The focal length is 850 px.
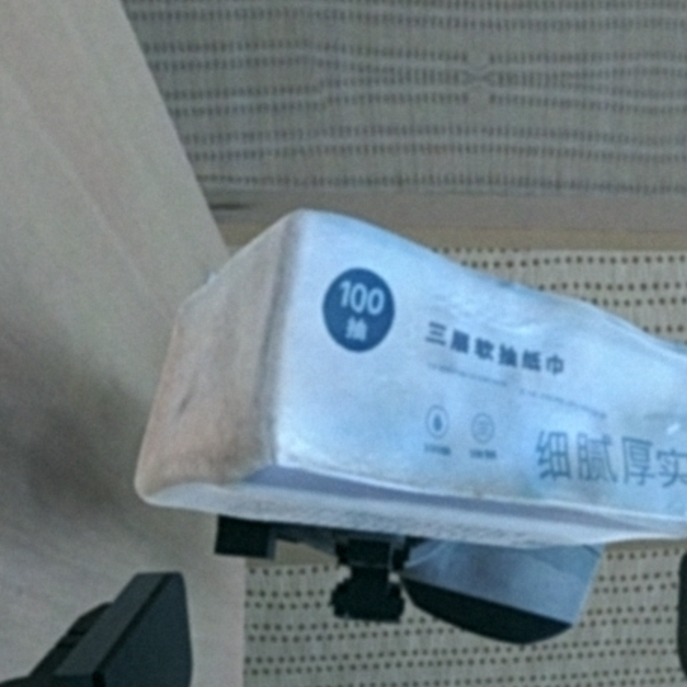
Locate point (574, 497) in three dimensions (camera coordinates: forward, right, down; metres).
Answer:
(0.215, 0.062, 0.041)

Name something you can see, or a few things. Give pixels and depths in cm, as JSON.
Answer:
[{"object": "white tissue packet", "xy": [417, 440], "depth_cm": 19.8}]

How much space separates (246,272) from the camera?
0.731 ft

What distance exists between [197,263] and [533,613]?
19.42 inches

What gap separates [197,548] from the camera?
2.489 ft

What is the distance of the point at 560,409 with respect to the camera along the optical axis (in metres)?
0.224

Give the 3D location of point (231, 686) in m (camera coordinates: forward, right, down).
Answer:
(0.862, -0.112, 0.357)

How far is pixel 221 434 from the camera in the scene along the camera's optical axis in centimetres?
19.7

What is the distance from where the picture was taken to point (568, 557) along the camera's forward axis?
0.468 meters

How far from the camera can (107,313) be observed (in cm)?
57.4

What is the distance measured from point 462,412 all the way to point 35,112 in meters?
0.362

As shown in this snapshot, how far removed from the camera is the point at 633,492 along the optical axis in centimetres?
22.4

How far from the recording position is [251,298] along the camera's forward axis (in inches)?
8.41

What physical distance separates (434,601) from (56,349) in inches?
10.01
